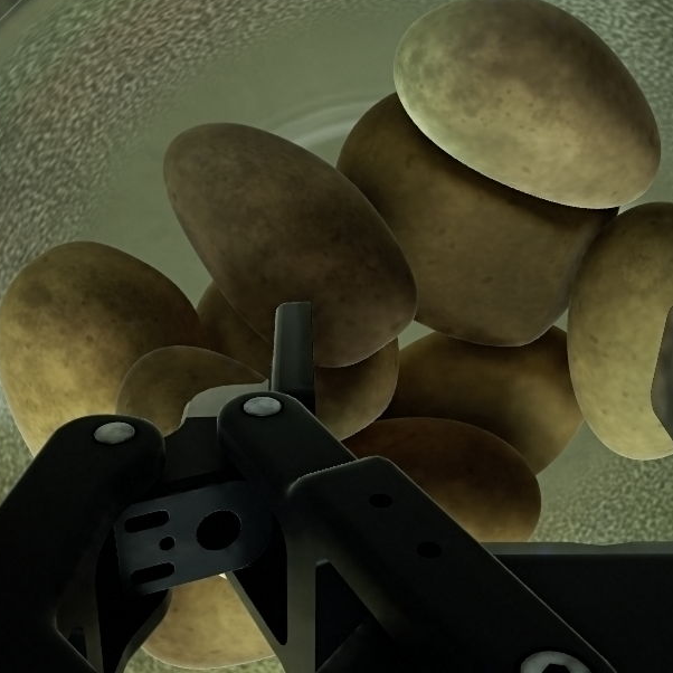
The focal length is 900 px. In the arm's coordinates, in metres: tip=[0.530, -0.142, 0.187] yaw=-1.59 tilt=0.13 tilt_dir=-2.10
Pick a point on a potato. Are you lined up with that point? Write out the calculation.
Potato: pixel (284, 202)
Going straight down, the gripper lands at: (391, 180)
Error right in the picture ≈ -0.032 m
Error up in the picture ≈ 0.000 m
Picture right, in the arm's axes = (cos(yaw), sin(yaw)) = (cos(-1.59), sin(-1.59)) = (-0.019, -1.000)
Picture up, in the arm's axes = (-sin(yaw), cos(yaw)) = (1.000, -0.019)
Move = error right × picture right + error up × picture up = -0.032 × (-0.019, -1.000) + 0.000 × (1.000, -0.019) = (0.001, 0.032) m
Goal = tip + move = (0.530, -0.142) + (0.001, 0.032) = (0.531, -0.110) m
Length of the move = √(0.001² + 0.032²) = 0.032 m
Lined up (within 0.02 m)? 0.032 ≥ 0.02, so no
